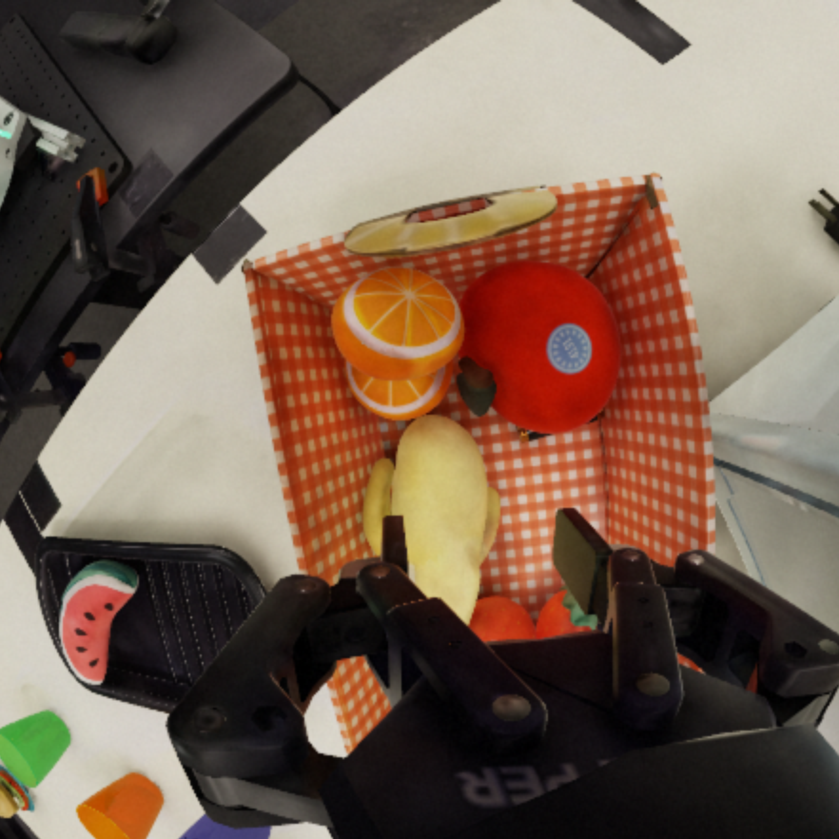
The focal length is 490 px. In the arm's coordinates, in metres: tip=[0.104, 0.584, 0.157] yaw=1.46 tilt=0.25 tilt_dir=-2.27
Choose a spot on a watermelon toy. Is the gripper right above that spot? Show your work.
Watermelon toy: pixel (84, 640)
Where the gripper would land: (484, 486)
Gap right in the picture ≈ -0.298 m
Gap up in the picture ≈ -0.130 m
Picture right, in the arm's axes = (cos(yaw), sin(yaw)) = (cos(1.46), sin(1.46)) = (0.111, 0.994)
Picture up, in the arm's axes = (-sin(yaw), cos(yaw)) = (-0.994, 0.111)
Move = gap right × picture right + gap up × picture up = -0.298 × (0.111, 0.994) + (-0.130) × (-0.994, 0.111) = (0.096, -0.311) m
Goal = tip + move = (0.104, 0.584) + (0.096, -0.311) = (0.200, 0.273) m
Distance to move = √(0.096² + (-0.311)²) = 0.325 m
Lined up (within 0.02 m)? 0.325 ≥ 0.02, so no
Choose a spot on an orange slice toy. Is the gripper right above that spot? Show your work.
Orange slice toy: pixel (406, 328)
Where the gripper would land: (484, 486)
Gap right in the picture ≈ -0.029 m
Gap up in the picture ≈ 0.075 m
Picture right, in the arm's axes = (cos(yaw), sin(yaw)) = (cos(1.46), sin(1.46)) = (0.111, 0.994)
Picture up, in the arm's axes = (-sin(yaw), cos(yaw)) = (-0.994, 0.111)
Move = gap right × picture right + gap up × picture up = -0.029 × (0.111, 0.994) + 0.075 × (-0.994, 0.111) = (-0.078, -0.021) m
Goal = tip + move = (0.104, 0.584) + (-0.078, -0.021) = (0.026, 0.563) m
Distance to move = √((-0.078)² + (-0.021)²) = 0.081 m
Lined up (within 0.02 m)? 0.081 ≥ 0.02, so no
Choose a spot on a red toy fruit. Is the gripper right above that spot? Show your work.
Red toy fruit: pixel (533, 349)
Where the gripper would land: (484, 486)
Gap right in the picture ≈ 0.022 m
Gap up in the picture ≈ 0.065 m
Picture right, in the arm's axes = (cos(yaw), sin(yaw)) = (cos(1.46), sin(1.46)) = (0.111, 0.994)
Picture up, in the arm's axes = (-sin(yaw), cos(yaw)) = (-0.994, 0.111)
Move = gap right × picture right + gap up × picture up = 0.022 × (0.111, 0.994) + 0.065 × (-0.994, 0.111) = (-0.062, 0.029) m
Goal = tip + move = (0.104, 0.584) + (-0.062, 0.029) = (0.042, 0.613) m
Distance to move = √((-0.062)² + 0.029²) = 0.068 m
Lined up (within 0.02 m)? 0.068 ≥ 0.02, so no
